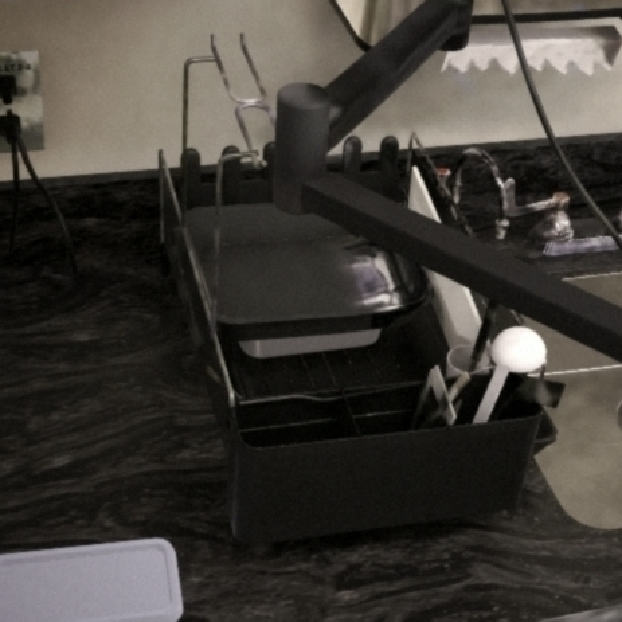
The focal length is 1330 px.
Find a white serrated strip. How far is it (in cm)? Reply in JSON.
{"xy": [556, 49], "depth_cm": 133.6}
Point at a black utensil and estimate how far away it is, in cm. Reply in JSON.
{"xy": [478, 348], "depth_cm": 116.0}
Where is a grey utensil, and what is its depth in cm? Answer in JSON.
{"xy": [445, 402], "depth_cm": 108.8}
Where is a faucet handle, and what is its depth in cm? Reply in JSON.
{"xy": [560, 198], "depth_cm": 157.3}
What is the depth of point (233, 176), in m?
1.413
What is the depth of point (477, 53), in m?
1.311
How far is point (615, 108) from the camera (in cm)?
161.8
